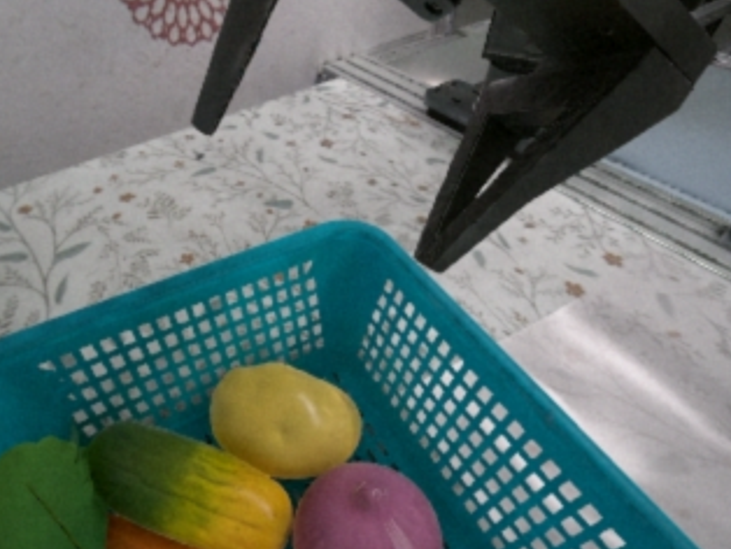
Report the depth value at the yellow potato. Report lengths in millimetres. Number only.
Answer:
240
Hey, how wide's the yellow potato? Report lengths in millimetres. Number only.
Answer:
60
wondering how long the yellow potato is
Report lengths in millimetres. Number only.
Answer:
91
